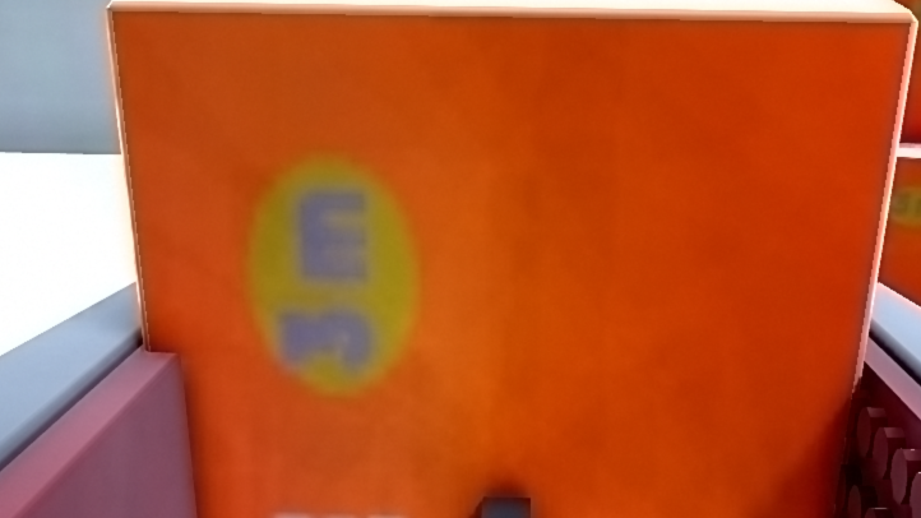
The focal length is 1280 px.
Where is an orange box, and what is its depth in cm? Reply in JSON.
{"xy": [443, 112], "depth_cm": 7.5}
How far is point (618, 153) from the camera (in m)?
0.07
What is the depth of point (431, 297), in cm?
8.0
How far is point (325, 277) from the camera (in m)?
0.08
